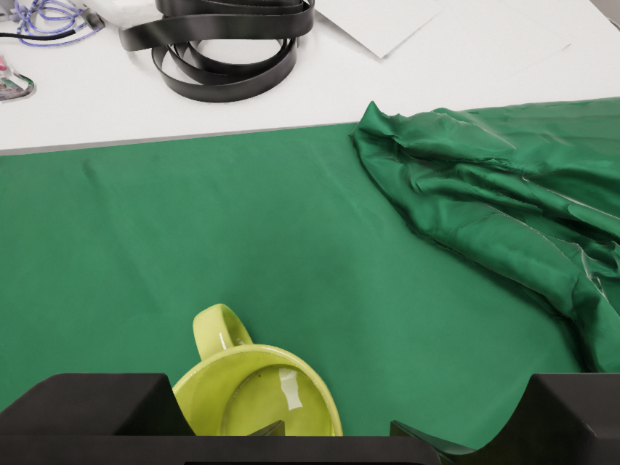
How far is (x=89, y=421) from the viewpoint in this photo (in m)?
0.040

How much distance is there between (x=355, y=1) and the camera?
0.470 metres

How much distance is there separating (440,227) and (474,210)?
0.043 m

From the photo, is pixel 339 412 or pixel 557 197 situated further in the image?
pixel 557 197

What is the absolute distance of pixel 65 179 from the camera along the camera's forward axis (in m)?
0.323

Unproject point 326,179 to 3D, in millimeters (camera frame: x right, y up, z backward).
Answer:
(19, 56, -303)

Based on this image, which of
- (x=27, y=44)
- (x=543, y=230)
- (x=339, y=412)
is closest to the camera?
(x=339, y=412)

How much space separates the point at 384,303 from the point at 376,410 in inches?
3.07

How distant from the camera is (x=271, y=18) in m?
0.365

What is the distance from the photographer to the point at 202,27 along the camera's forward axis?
0.356 m

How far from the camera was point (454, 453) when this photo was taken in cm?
7.5

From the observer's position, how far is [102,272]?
27.1 cm

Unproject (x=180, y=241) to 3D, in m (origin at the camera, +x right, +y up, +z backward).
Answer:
(-0.118, -0.009, -0.279)

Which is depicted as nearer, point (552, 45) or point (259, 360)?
point (259, 360)

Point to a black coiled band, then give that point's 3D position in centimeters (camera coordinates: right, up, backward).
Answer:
[218,19], at (-10.6, 24.9, -35.0)

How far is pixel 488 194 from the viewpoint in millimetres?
266

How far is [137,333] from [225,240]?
101 millimetres

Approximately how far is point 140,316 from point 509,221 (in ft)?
1.057

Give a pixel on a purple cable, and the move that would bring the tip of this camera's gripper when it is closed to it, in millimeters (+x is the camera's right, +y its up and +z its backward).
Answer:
[18, 15], offset (-485, 446, -372)
